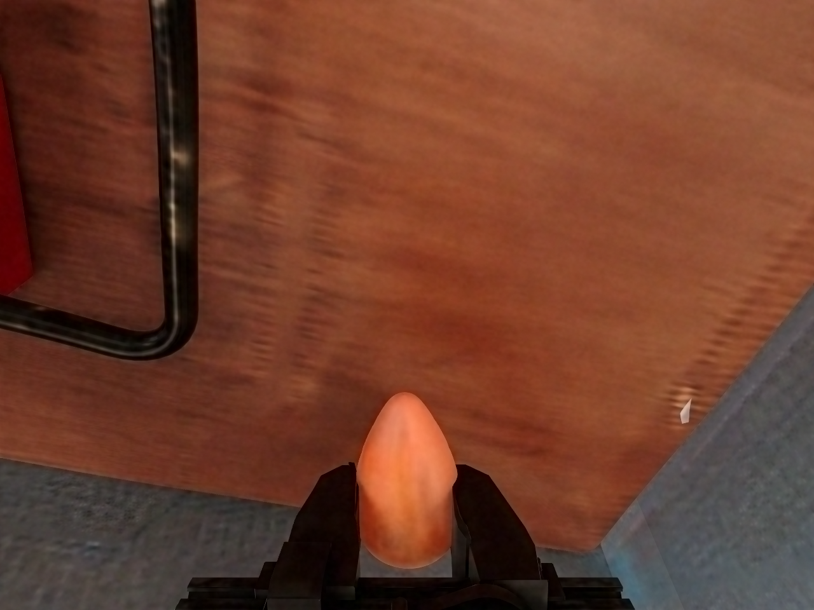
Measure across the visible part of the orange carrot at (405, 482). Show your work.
Real span ≈ 4.7 cm
Opposite edges: (398, 567), (413, 394)
Span in the image = sqrt((413 - 398)^2 + (567 - 394)^2) = 174 px
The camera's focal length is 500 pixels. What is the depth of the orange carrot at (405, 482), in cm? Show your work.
Distance = focal length * real span / span in the image = 500 * 4.7 / 174 = 13.5 cm
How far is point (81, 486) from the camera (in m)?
0.214
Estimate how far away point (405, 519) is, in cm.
13.2
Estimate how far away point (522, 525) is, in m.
0.123
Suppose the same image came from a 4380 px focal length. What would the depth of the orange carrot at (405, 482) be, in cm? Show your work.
Distance = focal length * real span / span in the image = 4380 * 4.7 / 174 = 118.3 cm
